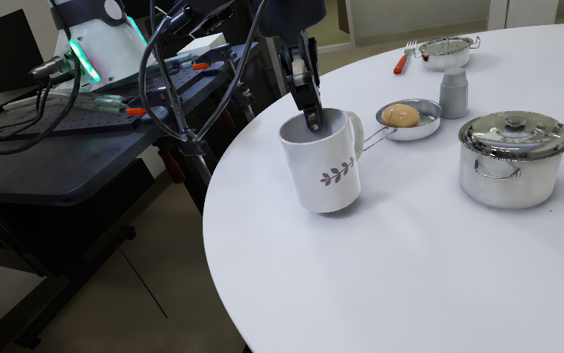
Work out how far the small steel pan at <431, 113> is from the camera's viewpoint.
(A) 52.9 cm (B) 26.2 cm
A
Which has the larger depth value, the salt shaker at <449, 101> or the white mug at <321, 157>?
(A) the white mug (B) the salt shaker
B
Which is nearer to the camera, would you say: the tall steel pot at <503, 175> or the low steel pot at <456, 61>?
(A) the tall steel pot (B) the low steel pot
A
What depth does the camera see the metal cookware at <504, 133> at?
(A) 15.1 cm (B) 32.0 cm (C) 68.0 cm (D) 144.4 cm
B
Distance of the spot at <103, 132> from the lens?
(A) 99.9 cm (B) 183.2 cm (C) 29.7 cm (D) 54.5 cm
D
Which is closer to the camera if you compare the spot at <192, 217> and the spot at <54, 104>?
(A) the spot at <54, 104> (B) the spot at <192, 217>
A
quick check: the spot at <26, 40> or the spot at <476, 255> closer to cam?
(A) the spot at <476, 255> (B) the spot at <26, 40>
A
